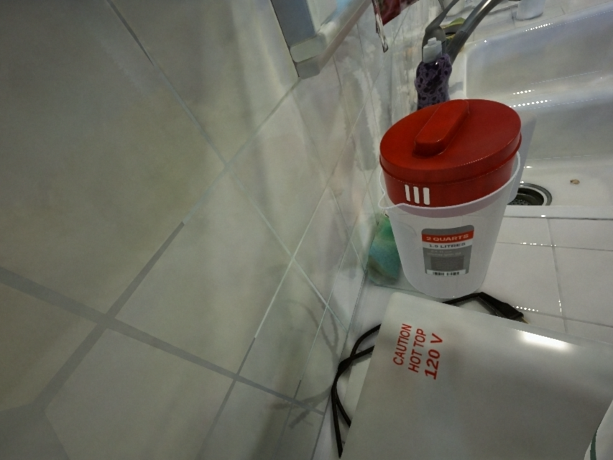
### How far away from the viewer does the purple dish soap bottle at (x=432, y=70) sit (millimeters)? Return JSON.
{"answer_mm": 456}

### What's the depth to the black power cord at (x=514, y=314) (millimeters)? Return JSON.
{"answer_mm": 342}

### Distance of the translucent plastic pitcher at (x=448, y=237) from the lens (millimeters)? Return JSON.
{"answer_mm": 288}

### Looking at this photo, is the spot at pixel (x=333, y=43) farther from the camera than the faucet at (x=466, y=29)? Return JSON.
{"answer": false}

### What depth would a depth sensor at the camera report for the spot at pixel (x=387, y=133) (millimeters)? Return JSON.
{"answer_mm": 299}

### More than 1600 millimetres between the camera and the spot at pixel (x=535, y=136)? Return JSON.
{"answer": false}

